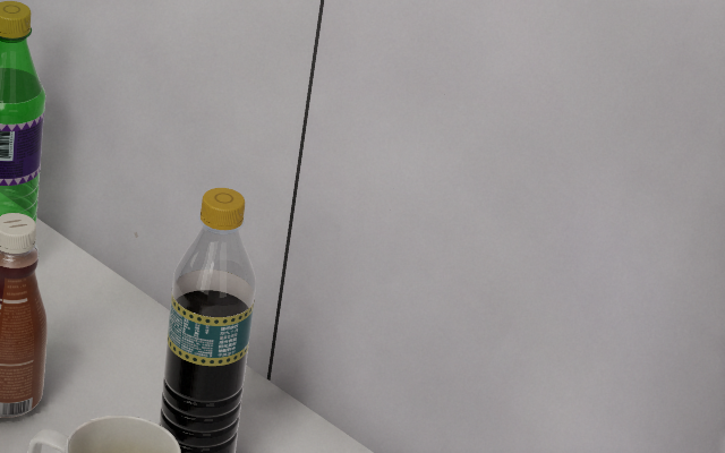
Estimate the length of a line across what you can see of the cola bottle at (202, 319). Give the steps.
Physical span ≈ 6.0 cm
Endpoints: (168, 316), (251, 325)
Apparent span = √((251 − 168)² + (325 − 316)²) = 83 px
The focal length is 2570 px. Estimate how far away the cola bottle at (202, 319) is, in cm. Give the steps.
Distance = focal length × physical span ÷ apparent span = 2570 × 6.0 ÷ 83 = 185.8 cm
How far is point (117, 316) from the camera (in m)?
2.095
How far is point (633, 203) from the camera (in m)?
1.721
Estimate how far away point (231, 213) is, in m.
1.806
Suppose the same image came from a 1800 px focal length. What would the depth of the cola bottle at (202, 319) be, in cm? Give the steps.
Distance = focal length × physical span ÷ apparent span = 1800 × 6.0 ÷ 83 = 130.1 cm
